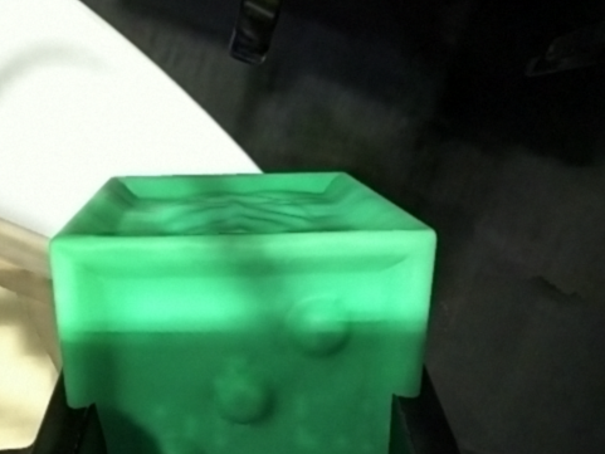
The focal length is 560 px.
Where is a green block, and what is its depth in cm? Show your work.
Position in the image: (235, 396)
Edges: (62, 366), (424, 350)
Size in pixels = sqrt((424 - 62)**2 + (366 - 350)**2) = 362 px
True size ~ 5.3 cm
Distance = focal length * true size / size in pixels = 560 * 5.3 / 362 = 8.2 cm
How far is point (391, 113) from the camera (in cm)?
95.0
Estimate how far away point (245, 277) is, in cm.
8.0
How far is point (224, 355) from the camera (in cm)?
8.5
